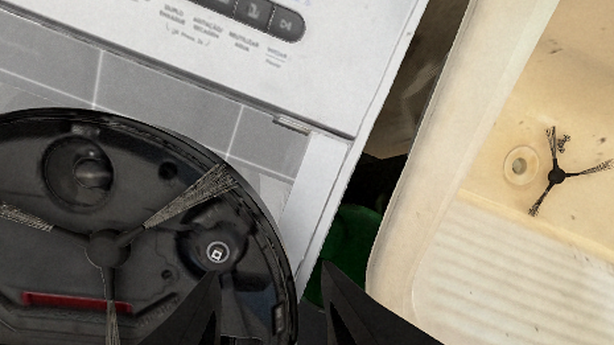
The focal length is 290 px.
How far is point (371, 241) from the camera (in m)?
0.659
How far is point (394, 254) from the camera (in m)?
0.236
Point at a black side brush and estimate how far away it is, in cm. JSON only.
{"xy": [111, 247], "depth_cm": 17.1}
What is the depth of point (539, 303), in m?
0.322
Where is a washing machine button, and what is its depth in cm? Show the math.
Pixel: (288, 27)
Edge pixels: (270, 18), (304, 33)
Span in pixels = √((304 - 270)² + (33 - 18)²) = 37 px
Physical span ≈ 2.7 cm
Depth = focal length · physical span / span in pixels = 290 · 2.7 / 37 = 21.2 cm
